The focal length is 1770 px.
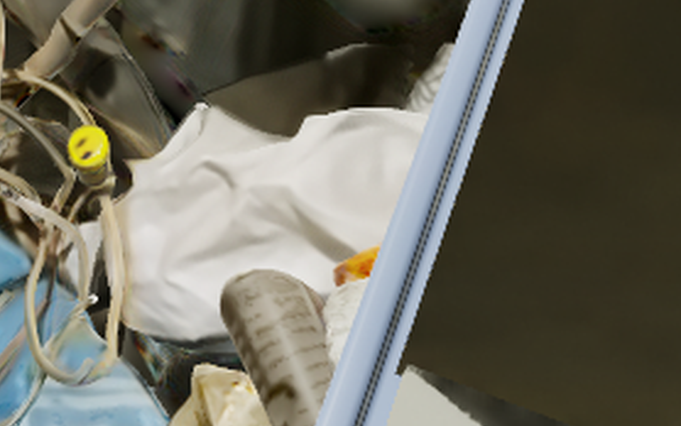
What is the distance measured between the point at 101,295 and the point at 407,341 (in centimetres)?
148.5

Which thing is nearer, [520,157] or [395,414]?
[520,157]

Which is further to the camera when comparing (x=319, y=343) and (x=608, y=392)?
(x=319, y=343)

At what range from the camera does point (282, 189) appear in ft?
4.234

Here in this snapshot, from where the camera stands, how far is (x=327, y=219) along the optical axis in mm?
1293

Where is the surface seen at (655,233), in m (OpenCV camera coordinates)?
(0.034, 0.002, 0.192)

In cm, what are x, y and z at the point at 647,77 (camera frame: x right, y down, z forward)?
(3.0, -1.3, 17.6)

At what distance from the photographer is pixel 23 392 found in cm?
134.6

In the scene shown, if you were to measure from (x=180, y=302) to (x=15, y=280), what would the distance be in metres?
0.169

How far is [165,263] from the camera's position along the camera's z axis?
1.356 meters

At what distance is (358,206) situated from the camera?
4.284 feet

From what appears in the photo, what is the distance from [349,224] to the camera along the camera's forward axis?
4.249ft

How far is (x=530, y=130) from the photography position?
186 mm

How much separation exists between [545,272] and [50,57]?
125.9cm

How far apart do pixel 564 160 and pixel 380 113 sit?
117.7 centimetres

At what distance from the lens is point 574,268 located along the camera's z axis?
19.9 centimetres
